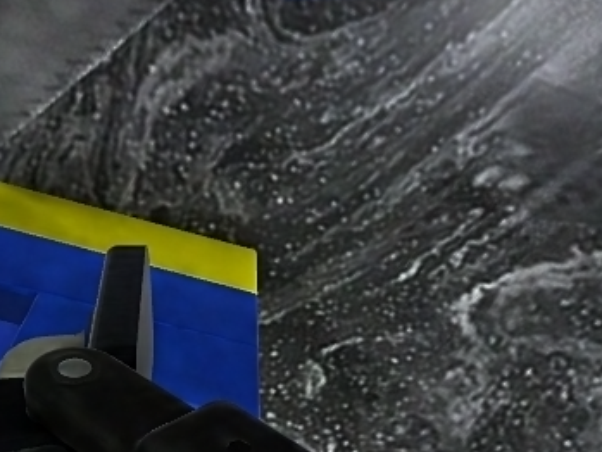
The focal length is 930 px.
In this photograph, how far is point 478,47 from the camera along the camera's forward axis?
12.32 inches

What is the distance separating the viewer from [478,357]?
352 millimetres

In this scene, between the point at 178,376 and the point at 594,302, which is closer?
the point at 178,376

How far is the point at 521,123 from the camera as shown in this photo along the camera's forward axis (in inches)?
12.70

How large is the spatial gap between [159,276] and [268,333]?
0.071m

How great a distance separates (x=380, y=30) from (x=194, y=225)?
3.65 inches

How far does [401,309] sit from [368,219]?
37mm

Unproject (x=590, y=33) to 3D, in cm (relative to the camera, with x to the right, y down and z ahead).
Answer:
(9.5, -6.4, 31.3)

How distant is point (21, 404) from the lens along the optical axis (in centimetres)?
11.6

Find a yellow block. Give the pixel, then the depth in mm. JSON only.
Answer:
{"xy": [94, 232], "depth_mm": 302}

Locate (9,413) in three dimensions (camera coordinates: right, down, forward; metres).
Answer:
(-0.036, 0.023, 0.114)

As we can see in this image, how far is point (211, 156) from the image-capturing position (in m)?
0.320

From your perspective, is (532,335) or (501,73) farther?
(532,335)

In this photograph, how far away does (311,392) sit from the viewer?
353 mm

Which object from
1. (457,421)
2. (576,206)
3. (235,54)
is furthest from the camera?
(457,421)

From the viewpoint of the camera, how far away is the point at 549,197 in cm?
33.2

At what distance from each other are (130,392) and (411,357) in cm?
25.1

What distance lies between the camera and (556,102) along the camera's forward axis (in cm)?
32.1
